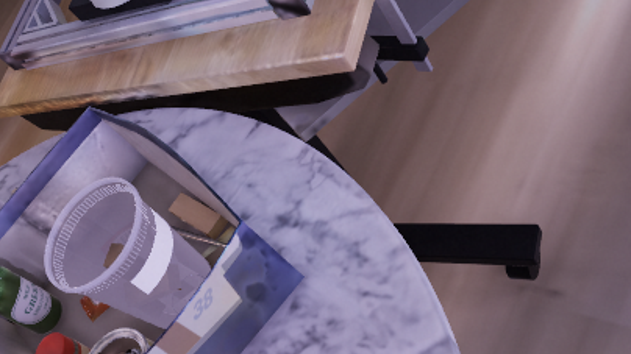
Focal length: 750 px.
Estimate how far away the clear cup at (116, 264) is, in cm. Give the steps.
Actual size ~ 9.6 cm
Edges: (91, 297), (157, 215)
Size in pixels = sqrt((157 - 91)**2 + (297 - 215)**2) = 105 px
Depth = focal length * actual size / size in pixels = 750 * 9.6 / 105 = 68.6 cm
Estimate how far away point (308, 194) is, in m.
0.76
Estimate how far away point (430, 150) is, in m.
1.63
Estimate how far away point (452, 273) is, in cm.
145.9
